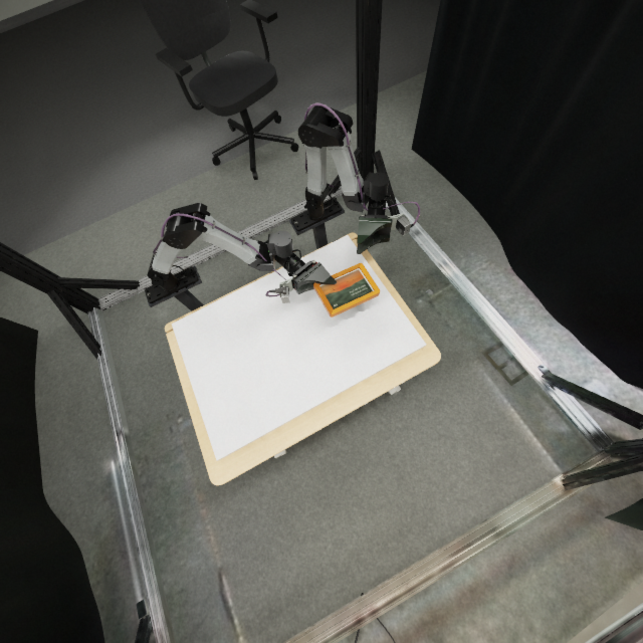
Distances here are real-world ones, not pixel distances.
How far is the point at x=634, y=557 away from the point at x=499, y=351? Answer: Somewhere around 0.88 meters.
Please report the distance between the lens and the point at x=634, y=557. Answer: About 1.15 meters from the camera.
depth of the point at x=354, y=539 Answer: Estimated at 1.28 meters.
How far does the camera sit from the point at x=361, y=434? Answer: Looks like 1.43 meters.
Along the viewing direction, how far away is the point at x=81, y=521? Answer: Around 1.42 meters.
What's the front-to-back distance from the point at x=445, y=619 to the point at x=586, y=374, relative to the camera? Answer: It's 0.27 meters deeper.
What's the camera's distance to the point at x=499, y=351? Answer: Maybe 1.50 meters.
